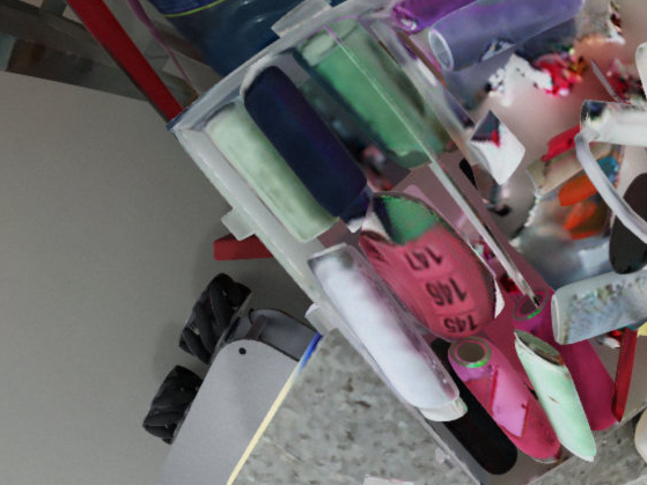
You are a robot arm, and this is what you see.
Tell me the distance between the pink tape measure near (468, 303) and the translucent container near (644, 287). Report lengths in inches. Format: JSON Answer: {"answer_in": 2.1}
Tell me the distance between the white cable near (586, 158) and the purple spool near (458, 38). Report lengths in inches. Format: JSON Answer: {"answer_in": 1.7}
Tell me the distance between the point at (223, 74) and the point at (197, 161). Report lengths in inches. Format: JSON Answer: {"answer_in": 11.2}
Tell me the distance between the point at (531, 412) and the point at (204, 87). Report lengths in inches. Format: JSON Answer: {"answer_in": 15.3}
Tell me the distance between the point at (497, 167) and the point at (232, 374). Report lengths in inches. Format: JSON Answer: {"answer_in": 26.0}
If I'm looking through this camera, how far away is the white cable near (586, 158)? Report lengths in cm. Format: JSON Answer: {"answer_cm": 7.8}
